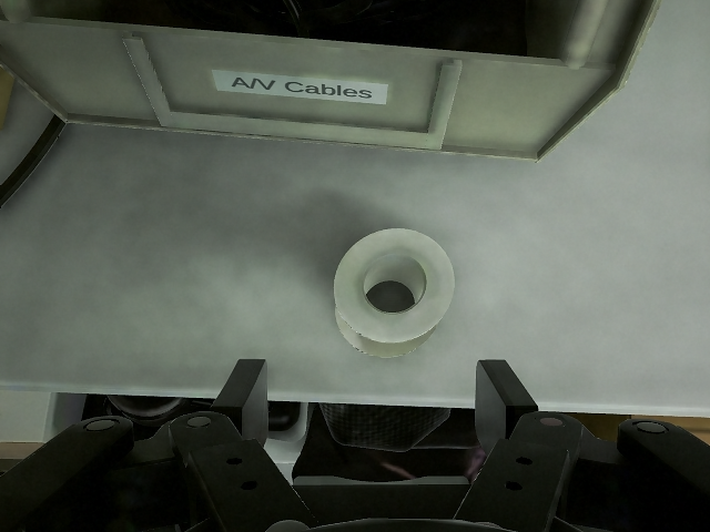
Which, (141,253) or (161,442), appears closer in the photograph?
(161,442)

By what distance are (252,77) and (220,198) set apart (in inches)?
2.96

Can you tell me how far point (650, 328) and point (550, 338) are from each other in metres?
0.041

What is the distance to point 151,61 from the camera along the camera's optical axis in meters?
0.228

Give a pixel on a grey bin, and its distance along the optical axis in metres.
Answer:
(227, 98), 0.243 metres

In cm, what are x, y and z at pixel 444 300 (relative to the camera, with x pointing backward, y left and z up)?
(-24.2, -3.2, -1.2)

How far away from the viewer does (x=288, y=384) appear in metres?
0.266

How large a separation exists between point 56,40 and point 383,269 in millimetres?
137

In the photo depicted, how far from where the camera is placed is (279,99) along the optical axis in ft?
0.791

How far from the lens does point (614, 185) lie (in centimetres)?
29.4

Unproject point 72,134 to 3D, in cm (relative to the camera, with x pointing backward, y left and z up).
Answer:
(-30.3, 12.5, 5.8)

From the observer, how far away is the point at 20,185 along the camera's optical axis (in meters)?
0.291

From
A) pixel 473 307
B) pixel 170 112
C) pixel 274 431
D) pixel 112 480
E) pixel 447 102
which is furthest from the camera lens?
pixel 274 431

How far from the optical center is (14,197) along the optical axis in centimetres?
29.2

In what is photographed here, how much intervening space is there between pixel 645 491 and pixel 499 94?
14.0 cm

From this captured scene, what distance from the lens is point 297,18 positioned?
239 mm

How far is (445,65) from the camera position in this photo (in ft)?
0.697

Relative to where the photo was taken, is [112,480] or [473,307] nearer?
[112,480]
